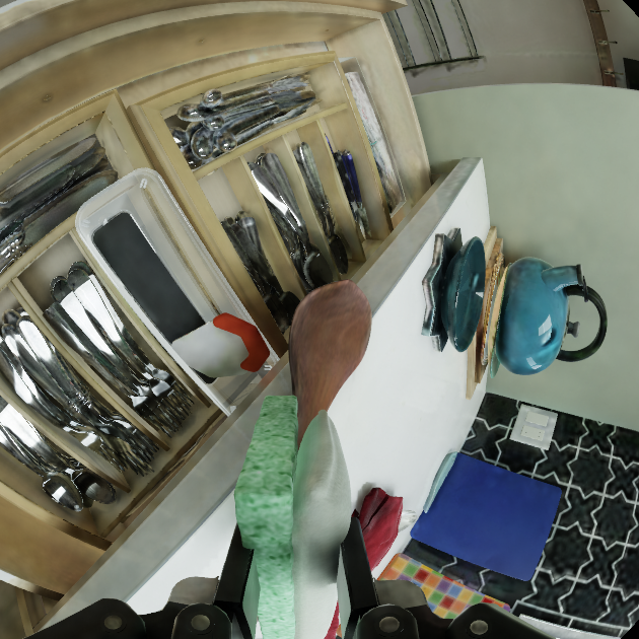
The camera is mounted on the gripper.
As seen in the photo, which lies farther from the camera: the metal cutlery at x=251, y=252 or the fork at x=160, y=388?

metal cutlery

From this vantage point, how far off is point x=479, y=285, in inches? A rough figure will do.

14

Guess how far point x=265, y=382 is from the lens. Answer in inches. A rough figure will do.

10

How much distance separates the camera from the blue kettle at x=539, y=299, in inches? A rough figure will do.

15

Is the distance from the camera to point x=23, y=315 greater than the distance to point x=242, y=486?

yes

